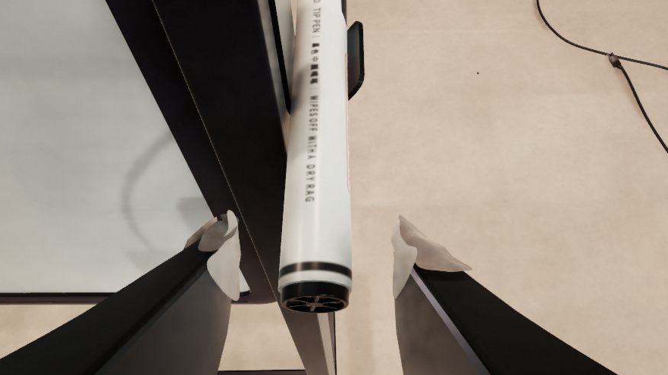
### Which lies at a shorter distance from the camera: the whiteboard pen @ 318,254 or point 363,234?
whiteboard pen @ 318,254

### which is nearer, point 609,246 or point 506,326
point 506,326

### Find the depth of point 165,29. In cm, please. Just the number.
9.5

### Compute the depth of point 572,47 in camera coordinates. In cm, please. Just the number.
130.7

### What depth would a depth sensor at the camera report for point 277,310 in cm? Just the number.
95.0

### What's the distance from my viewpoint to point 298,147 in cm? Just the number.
11.2

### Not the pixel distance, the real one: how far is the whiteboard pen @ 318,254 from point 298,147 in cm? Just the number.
2.7

